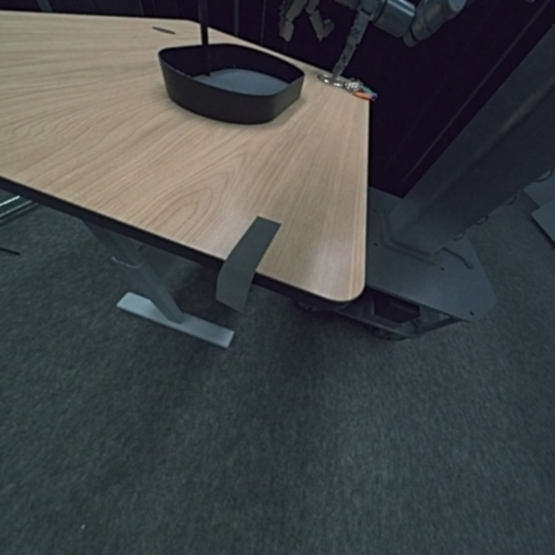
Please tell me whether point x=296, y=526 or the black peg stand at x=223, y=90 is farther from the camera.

point x=296, y=526

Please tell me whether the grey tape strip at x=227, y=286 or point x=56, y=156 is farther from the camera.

point x=56, y=156

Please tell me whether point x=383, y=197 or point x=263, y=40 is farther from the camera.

point x=263, y=40

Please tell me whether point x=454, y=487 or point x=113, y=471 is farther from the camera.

point x=454, y=487

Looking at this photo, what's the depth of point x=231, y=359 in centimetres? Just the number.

67.7

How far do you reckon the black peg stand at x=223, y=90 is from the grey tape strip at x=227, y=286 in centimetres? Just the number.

23.1

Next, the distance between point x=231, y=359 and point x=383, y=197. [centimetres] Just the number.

87.7

